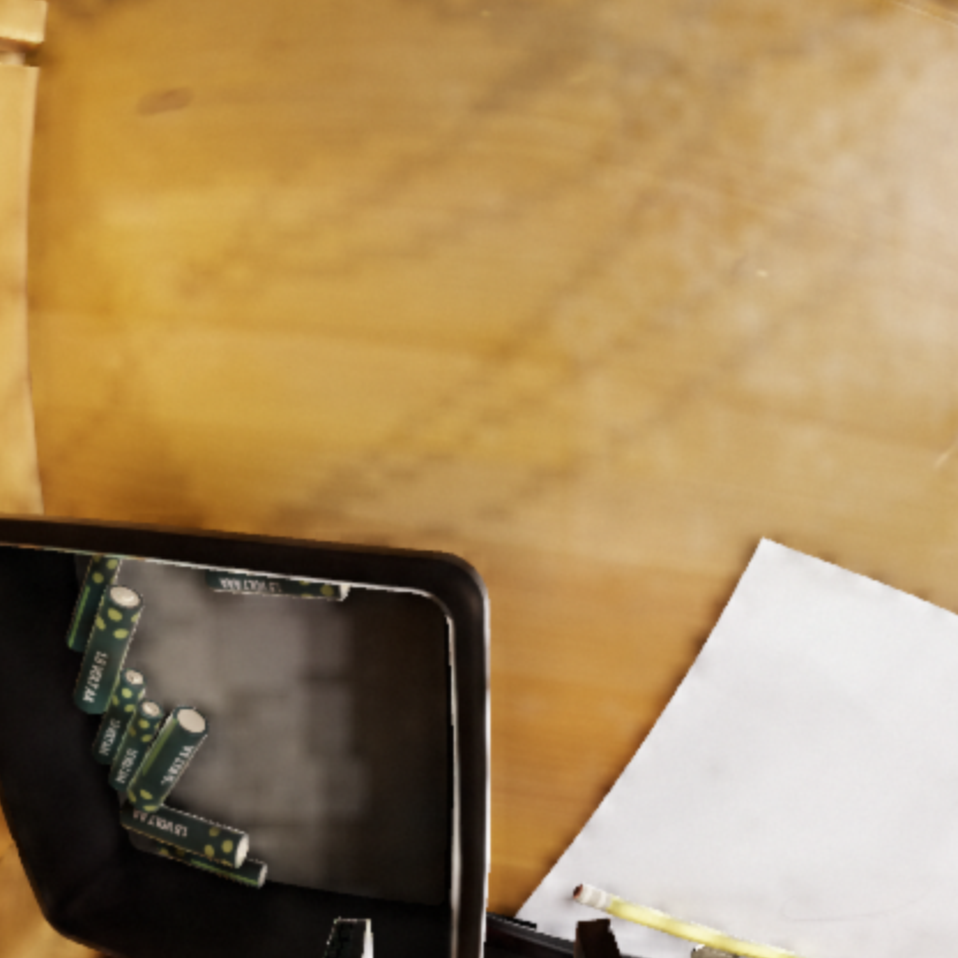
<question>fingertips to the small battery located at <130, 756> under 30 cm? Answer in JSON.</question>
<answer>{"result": true}</answer>
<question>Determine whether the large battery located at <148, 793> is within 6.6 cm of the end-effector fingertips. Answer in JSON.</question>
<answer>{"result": false}</answer>
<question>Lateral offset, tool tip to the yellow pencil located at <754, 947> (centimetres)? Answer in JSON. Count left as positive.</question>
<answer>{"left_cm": -12.6}</answer>
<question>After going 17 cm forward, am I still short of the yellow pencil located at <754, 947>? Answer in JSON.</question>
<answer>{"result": false}</answer>
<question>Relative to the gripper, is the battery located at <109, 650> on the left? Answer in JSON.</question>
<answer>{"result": true}</answer>
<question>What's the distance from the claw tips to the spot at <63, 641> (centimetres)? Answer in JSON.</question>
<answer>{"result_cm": 17.3}</answer>
